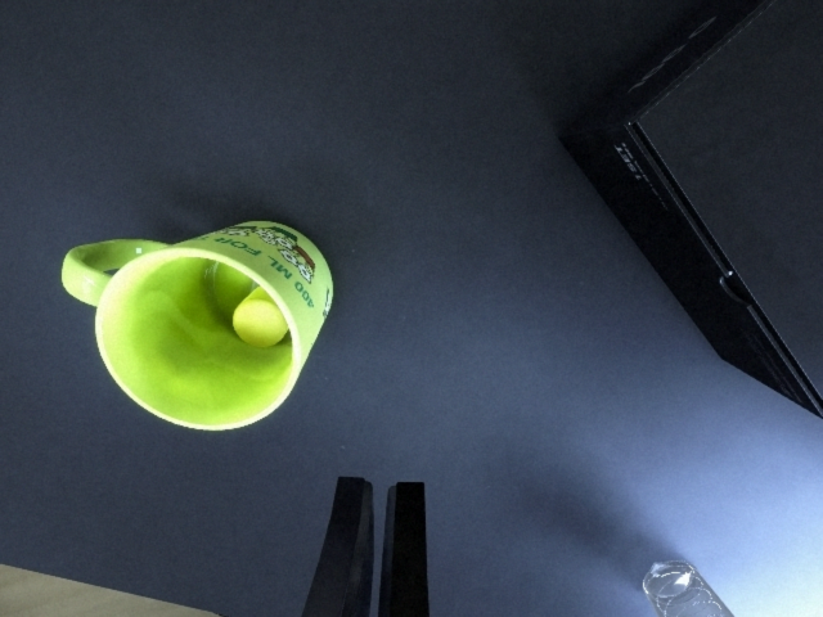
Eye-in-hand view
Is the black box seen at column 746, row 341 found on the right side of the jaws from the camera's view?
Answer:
Yep
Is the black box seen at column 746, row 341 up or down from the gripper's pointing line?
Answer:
Move the gripper down.
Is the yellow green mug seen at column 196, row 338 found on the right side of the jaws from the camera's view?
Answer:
Nope
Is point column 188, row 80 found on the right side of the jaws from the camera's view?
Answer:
Nope
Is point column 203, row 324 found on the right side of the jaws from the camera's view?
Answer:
Nope
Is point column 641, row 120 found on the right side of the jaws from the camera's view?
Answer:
Yep
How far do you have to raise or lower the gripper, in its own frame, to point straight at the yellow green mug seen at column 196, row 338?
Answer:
Move the gripper 2.2 cm down.
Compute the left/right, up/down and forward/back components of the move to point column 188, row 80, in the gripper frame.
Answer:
The gripper should go 11.7 cm left, 11.6 cm up and 18.8 cm forward.
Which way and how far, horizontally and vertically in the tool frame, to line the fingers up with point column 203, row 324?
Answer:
Move 11.9 cm left and 1.9 cm down.
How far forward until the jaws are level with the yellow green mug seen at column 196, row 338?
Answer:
Roughly 14.9 cm ahead of the tips.
